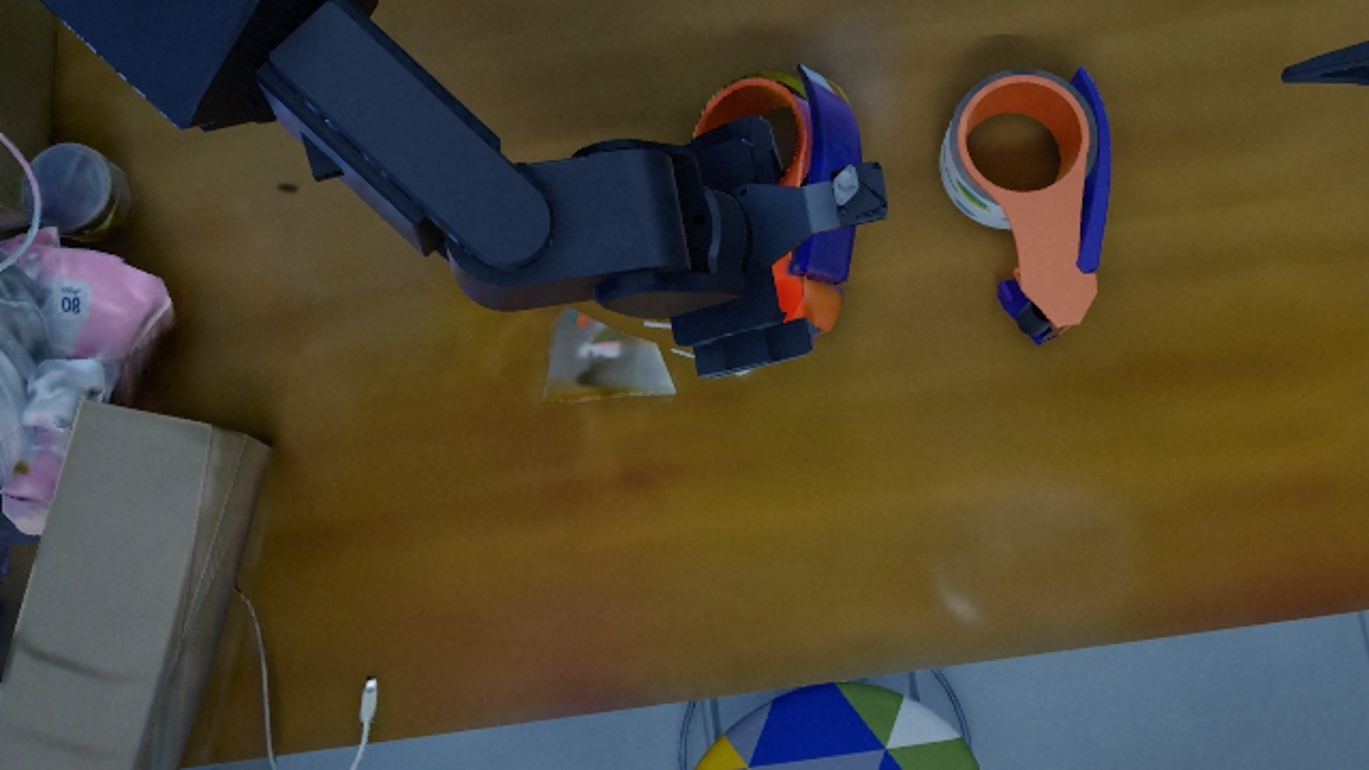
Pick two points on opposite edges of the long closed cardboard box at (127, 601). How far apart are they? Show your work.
Actual size ≈ 11.7 cm
Edge pixels: (30, 575), (223, 628)
Size in pixels = √((223 - 30)² + (628 - 575)²) = 200 px
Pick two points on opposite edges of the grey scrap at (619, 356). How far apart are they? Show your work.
Actual size ≈ 7.2 cm
Edge pixels: (550, 356), (660, 356)
Size in pixels = 660 - 550 = 110 px
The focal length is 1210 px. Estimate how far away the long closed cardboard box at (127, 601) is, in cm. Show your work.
Distance from the camera = focal length · actual size / size in pixels = 1210 · 11.7 / 200 = 70.8 cm
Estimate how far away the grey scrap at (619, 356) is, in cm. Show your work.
Distance from the camera = focal length · actual size / size in pixels = 1210 · 7.2 / 110 = 79.2 cm
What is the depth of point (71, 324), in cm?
75.1
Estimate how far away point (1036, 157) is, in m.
0.77
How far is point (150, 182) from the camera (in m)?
0.82
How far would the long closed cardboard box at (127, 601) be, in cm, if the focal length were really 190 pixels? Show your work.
Distance from the camera = focal length · actual size / size in pixels = 190 · 11.7 / 200 = 11.1 cm
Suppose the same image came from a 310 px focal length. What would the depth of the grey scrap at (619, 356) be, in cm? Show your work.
Distance from the camera = focal length · actual size / size in pixels = 310 · 7.2 / 110 = 20.3 cm
